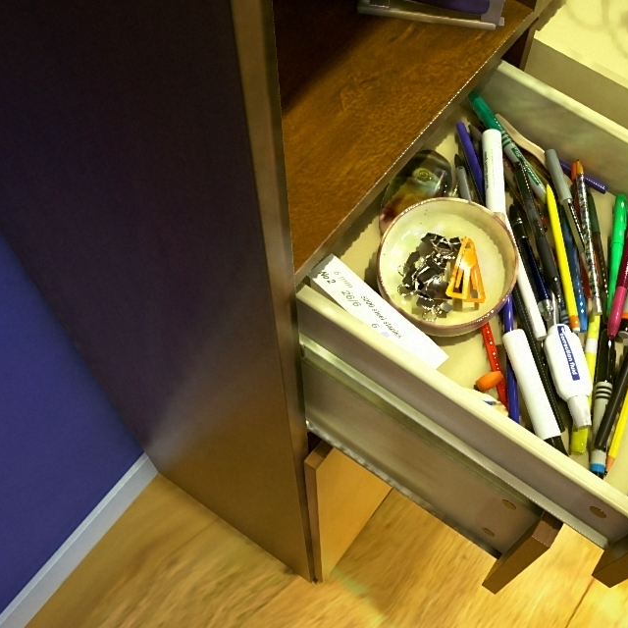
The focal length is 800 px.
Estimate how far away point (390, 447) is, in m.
0.72
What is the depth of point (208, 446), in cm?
104.1
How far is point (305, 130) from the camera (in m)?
0.59
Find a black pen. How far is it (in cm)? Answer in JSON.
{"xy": [549, 269], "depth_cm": 67.3}
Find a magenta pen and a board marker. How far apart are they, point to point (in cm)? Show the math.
Magenta pen: at (611, 333), depth ≈ 64.3 cm
Board marker: at (518, 357), depth ≈ 62.4 cm
Gap across the image ≈ 7.9 cm
Depth gap = 64.3 − 62.4 = 1.9 cm
Straight-line distance = √(gap across the image² + depth gap²) = √(7.9² + 1.9²) = 8.1 cm
